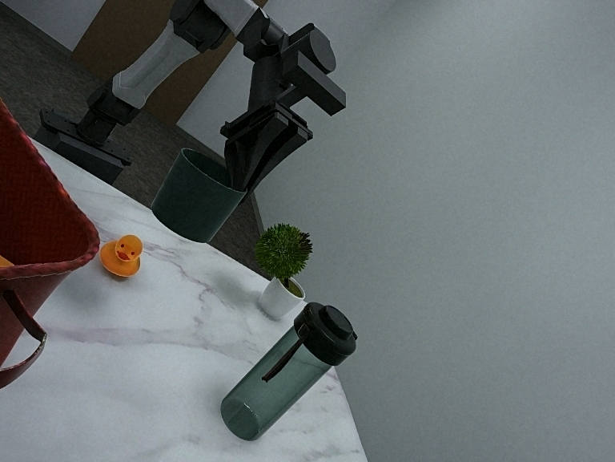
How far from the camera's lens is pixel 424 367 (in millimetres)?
1860

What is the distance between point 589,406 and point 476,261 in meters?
0.697

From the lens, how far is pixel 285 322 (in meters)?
1.032

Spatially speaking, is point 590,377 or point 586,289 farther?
point 586,289

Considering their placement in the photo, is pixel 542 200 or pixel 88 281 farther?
pixel 542 200

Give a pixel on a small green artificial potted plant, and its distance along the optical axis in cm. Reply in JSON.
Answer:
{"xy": [283, 252], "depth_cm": 86.9}

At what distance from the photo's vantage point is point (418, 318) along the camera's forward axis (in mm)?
2016

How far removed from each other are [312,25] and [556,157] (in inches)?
62.72

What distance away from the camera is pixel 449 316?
1898 millimetres

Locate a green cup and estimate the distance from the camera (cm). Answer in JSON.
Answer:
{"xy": [194, 179], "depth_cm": 56.1}

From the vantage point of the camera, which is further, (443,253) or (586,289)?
(443,253)

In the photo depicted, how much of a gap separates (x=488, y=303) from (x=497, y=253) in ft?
0.701

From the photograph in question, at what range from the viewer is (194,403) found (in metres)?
0.651

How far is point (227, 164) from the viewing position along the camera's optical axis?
63.6 cm

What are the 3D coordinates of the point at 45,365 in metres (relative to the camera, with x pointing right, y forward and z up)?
(-0.288, 0.535, -0.147)

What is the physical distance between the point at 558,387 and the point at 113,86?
1442 mm

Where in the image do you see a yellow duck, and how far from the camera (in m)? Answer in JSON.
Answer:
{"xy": [122, 259], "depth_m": 0.724}

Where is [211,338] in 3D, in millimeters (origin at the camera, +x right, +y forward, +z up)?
(-156, 795, -176)

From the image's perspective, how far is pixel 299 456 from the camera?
717 mm

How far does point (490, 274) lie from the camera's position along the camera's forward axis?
1.852m
